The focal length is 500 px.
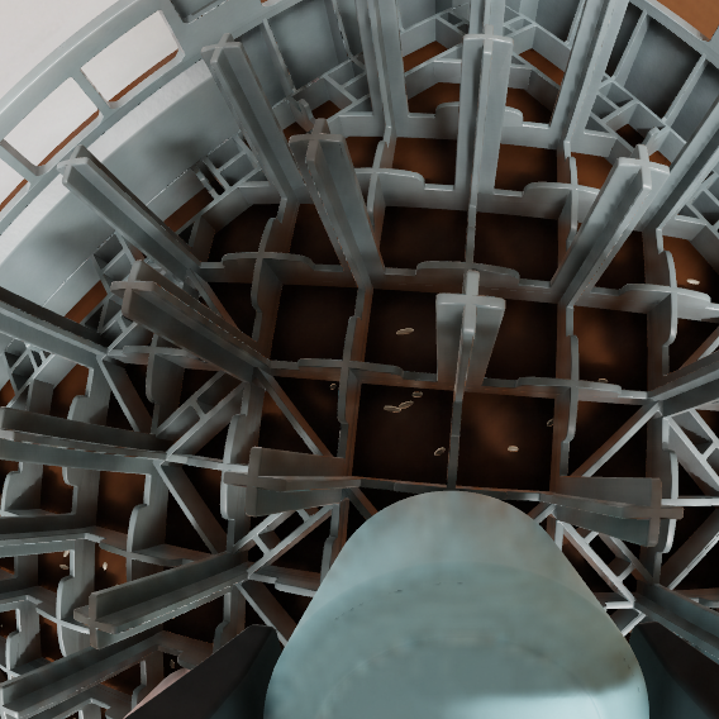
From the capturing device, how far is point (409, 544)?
0.253 ft

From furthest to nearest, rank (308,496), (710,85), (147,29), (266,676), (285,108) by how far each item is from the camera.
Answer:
1. (147,29)
2. (285,108)
3. (710,85)
4. (308,496)
5. (266,676)

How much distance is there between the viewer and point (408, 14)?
0.22 m

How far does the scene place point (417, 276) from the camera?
0.18 metres

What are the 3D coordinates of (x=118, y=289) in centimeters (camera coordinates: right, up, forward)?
(-5.6, 1.6, 10.6)

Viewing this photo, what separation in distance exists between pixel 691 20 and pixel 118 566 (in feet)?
1.29

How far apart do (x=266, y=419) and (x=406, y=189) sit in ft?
0.34

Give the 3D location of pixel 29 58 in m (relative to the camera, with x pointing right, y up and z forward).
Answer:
(-0.188, 0.161, 0.200)

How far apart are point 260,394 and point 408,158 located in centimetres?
12.0

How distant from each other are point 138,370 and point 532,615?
19.6 cm

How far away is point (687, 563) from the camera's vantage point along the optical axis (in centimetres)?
13.7

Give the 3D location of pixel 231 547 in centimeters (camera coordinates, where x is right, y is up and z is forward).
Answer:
(-4.7, -6.5, 16.5)

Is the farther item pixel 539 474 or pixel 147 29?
pixel 147 29

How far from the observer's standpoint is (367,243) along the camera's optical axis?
155mm

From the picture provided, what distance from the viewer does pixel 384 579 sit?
62 mm

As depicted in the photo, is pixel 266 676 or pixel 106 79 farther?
pixel 106 79

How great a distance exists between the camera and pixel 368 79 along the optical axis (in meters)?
0.17

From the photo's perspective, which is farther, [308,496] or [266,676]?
[308,496]

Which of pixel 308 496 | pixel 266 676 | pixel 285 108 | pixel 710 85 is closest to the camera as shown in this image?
pixel 266 676

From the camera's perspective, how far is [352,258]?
0.15 meters

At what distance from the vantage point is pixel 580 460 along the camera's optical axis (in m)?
0.17

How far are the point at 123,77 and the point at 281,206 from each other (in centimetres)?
17.3

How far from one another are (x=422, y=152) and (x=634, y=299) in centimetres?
11.3
